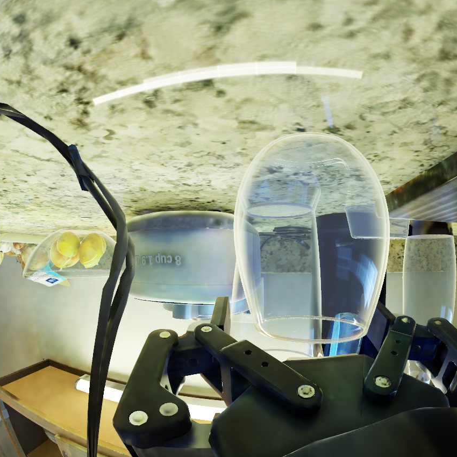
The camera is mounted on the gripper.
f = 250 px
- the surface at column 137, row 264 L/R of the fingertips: left
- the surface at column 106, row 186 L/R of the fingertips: left
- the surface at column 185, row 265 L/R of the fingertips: left
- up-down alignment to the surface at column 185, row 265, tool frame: down by 1.7 cm
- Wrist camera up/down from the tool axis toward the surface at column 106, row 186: up
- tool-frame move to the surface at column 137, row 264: left by 17.8 cm, down by 1.7 cm, forward by 14.1 cm
